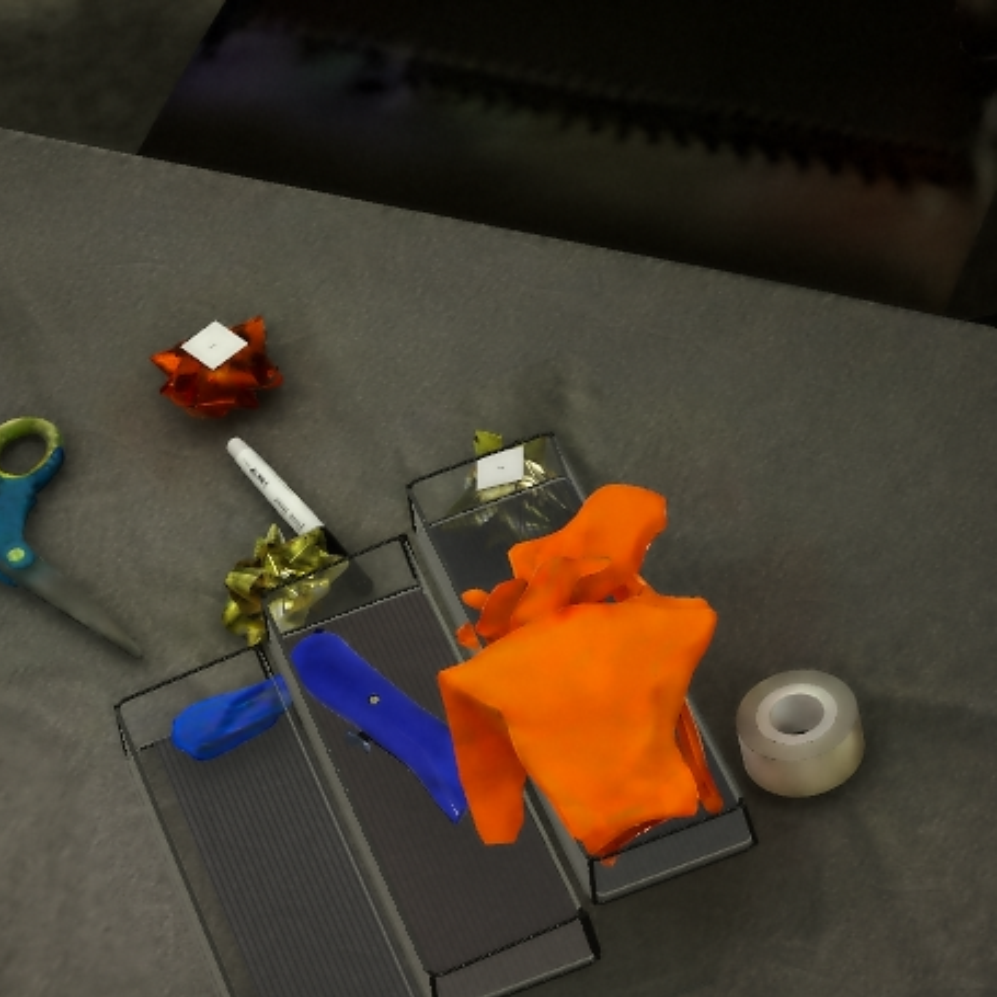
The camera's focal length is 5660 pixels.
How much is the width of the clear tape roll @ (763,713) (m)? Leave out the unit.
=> 0.05
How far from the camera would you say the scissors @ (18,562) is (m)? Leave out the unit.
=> 2.70
